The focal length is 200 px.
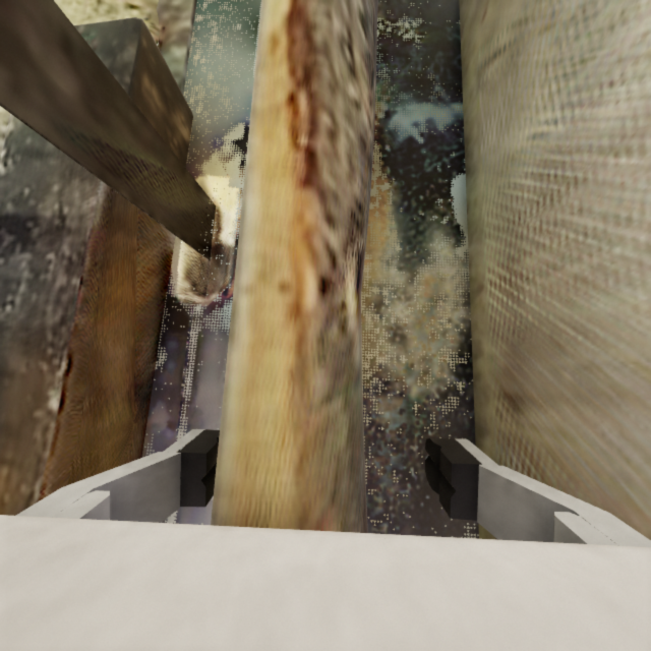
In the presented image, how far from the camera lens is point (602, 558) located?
0.099ft

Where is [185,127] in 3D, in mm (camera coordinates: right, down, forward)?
(-119, -169, 173)

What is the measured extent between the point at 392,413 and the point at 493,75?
0.250 meters

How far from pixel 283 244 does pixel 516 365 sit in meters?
0.143

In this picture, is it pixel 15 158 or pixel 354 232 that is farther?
pixel 15 158

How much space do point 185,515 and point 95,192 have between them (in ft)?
0.707

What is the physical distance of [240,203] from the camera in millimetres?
171

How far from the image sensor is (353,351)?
71 millimetres

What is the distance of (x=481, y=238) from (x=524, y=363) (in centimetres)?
9.2

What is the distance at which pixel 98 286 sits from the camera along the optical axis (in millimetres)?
115

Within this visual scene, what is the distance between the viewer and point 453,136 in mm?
175

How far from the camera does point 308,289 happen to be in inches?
2.07

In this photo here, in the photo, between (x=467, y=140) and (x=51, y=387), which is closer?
(x=51, y=387)

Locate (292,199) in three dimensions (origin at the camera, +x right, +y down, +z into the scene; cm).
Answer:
(-0.9, -3.4, 5.5)

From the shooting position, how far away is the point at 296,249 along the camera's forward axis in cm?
5.3

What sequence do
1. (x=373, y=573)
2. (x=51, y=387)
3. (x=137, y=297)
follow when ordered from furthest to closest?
(x=137, y=297) > (x=51, y=387) > (x=373, y=573)

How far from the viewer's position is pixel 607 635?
2.2 centimetres
